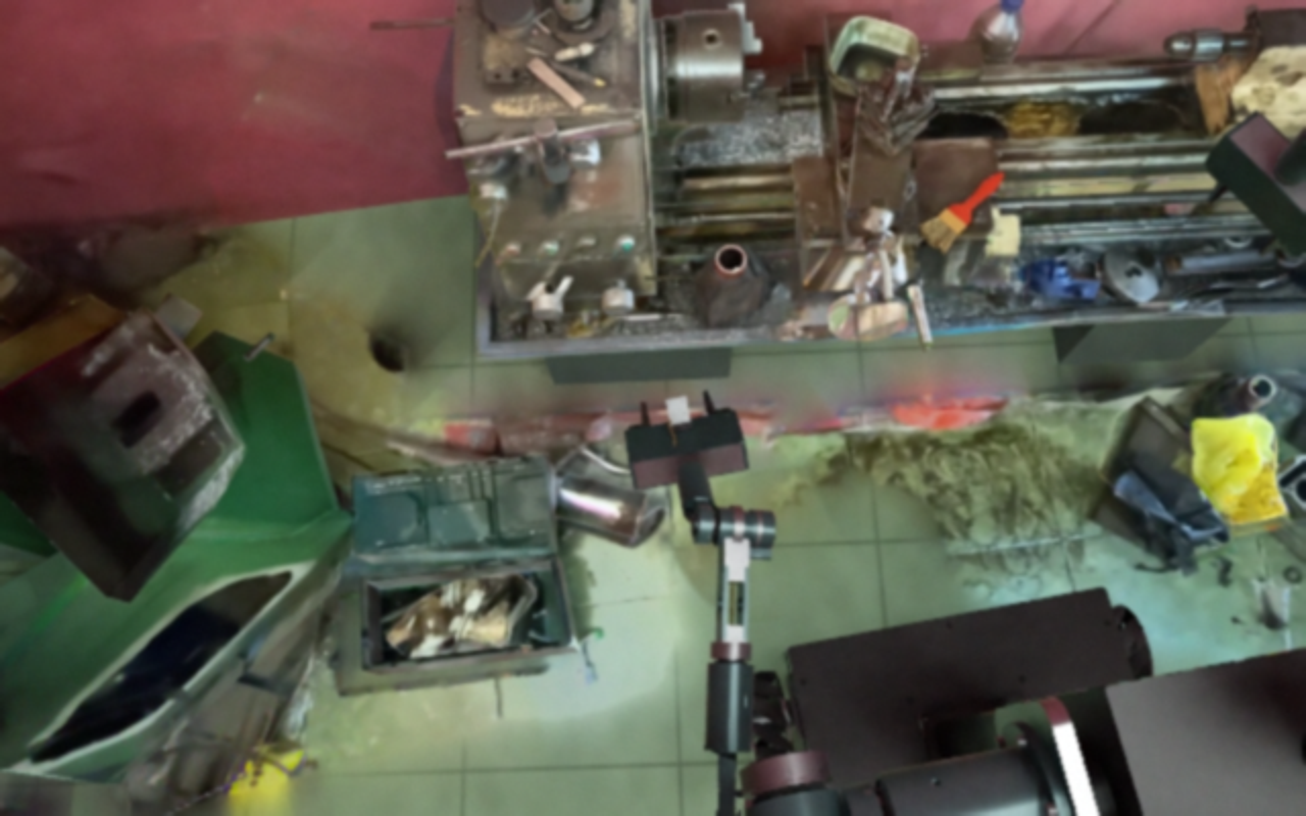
Input: Is it the dark scrap at (x=1196, y=527) or the blue capped plastic bottle at (x=1005, y=43) that's closer to the camera?
Output: the blue capped plastic bottle
